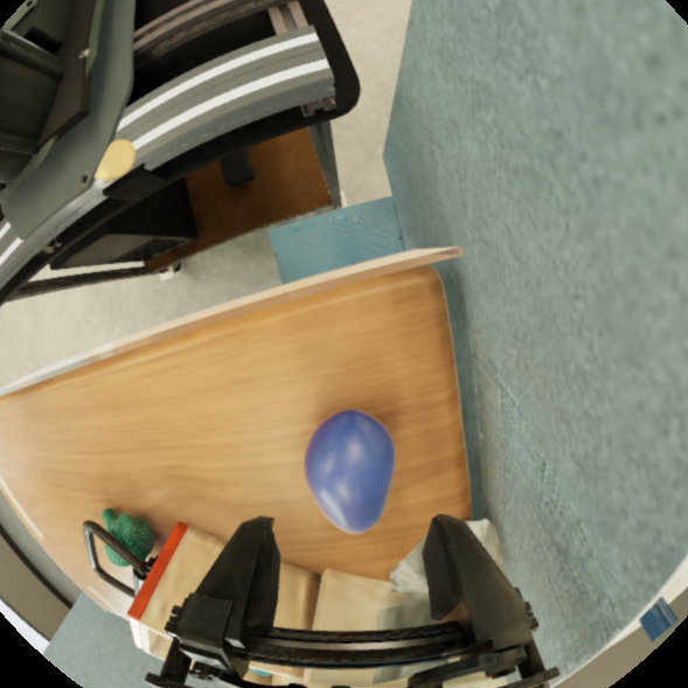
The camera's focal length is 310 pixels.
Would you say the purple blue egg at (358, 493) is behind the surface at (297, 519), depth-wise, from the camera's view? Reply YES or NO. NO.
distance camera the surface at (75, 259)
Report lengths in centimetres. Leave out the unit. 35.4
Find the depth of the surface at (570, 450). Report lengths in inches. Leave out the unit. 2.7
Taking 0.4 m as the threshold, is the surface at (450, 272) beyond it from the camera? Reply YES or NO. NO.
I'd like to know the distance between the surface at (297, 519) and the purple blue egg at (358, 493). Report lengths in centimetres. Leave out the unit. 8.4
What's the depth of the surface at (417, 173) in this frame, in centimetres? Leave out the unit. 16.6
